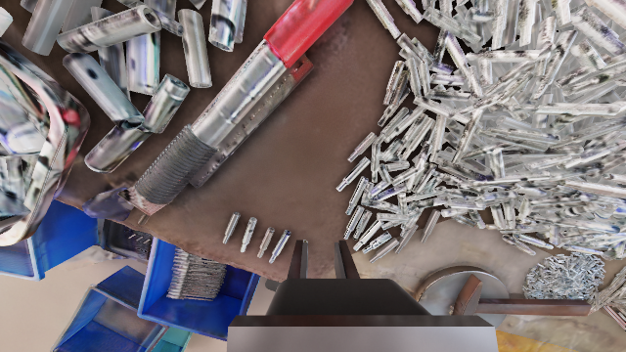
Input: From this vantage point, how far off is the spot at pixel (46, 343) in m?
Output: 1.041
Input: depth of the spot at pixel (255, 202)
Use m.
Output: 0.231
Input: What depth would a depth sensor at the camera report for the spot at pixel (392, 108) in m?
Output: 0.194
